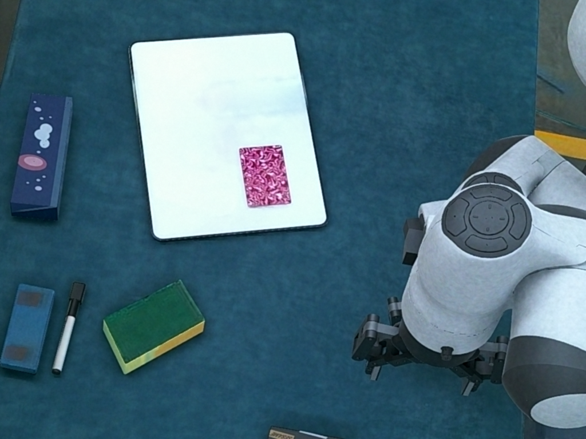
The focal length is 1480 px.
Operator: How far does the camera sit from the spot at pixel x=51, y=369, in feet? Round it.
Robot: around 6 ft
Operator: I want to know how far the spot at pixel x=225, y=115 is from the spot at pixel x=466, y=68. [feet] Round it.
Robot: around 1 ft
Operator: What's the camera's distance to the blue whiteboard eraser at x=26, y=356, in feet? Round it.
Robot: around 6 ft
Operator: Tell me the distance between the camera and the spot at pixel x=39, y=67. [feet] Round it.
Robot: around 6 ft
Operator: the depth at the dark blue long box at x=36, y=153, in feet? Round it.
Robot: around 6 ft
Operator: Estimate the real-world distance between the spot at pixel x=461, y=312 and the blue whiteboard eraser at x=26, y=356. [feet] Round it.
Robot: around 2 ft
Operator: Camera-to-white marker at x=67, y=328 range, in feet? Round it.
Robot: around 6 ft
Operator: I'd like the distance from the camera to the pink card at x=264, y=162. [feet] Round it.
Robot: around 6 ft
